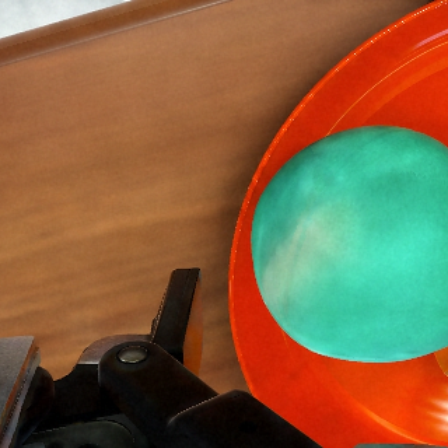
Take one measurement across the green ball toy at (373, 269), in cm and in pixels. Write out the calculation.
Physical size ≈ 6.0 cm
Opposite edges: (355, 127), (385, 362)
Size in pixels = √((385 - 355)² + (362 - 127)²) = 237 px
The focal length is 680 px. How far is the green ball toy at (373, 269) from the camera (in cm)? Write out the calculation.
Depth = focal length · physical size / size in pixels = 680 · 6.0 / 237 = 17.2 cm
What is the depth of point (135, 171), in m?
0.216
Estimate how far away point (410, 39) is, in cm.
19.2
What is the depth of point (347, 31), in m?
0.200
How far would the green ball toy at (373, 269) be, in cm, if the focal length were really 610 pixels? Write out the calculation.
Depth = focal length · physical size / size in pixels = 610 · 6.0 / 237 = 15.4 cm
